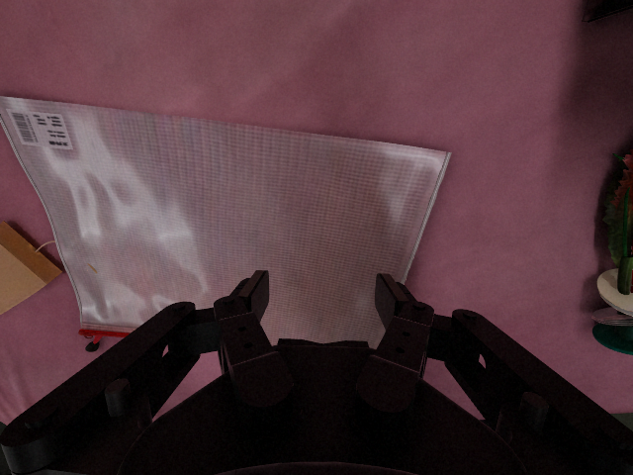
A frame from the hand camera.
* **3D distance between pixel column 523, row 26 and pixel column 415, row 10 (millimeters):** 61
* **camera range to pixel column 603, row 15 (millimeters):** 124
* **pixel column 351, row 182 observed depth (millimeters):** 184
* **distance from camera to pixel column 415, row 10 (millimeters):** 140
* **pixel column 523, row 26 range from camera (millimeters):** 138
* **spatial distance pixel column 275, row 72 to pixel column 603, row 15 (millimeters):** 176
